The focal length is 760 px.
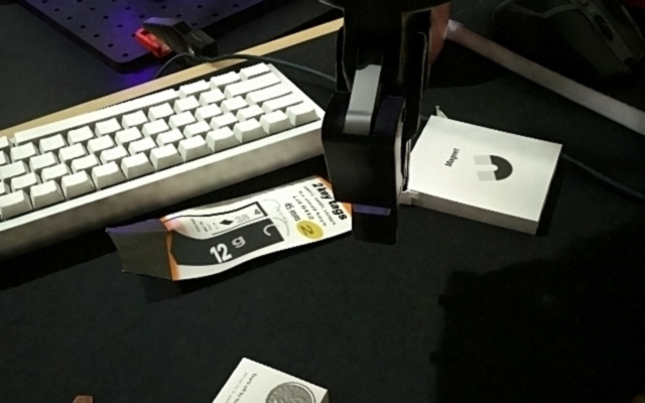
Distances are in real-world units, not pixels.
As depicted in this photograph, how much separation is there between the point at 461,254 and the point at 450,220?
0.100 ft

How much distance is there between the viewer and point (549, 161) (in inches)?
19.96

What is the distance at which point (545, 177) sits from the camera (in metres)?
0.495

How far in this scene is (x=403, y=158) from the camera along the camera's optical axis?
32.6 centimetres

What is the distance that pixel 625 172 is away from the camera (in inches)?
20.19

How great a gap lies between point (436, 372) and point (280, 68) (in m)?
0.317

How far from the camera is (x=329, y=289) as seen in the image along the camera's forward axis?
0.445 metres

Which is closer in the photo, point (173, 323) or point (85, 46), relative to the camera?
point (173, 323)

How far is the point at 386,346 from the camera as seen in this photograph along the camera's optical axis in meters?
0.413

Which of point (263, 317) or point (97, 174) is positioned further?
point (97, 174)

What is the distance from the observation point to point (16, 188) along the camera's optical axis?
0.468 meters

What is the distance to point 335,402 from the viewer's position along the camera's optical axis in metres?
0.387

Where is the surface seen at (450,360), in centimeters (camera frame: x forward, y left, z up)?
(40.4, -6.8, -8.4)

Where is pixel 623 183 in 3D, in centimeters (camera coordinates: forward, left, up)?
(50.5, -19.8, 1.2)

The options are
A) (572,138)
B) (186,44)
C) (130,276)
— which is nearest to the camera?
(130,276)

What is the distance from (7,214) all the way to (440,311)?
0.259 meters

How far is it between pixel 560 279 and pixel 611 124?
0.165 metres
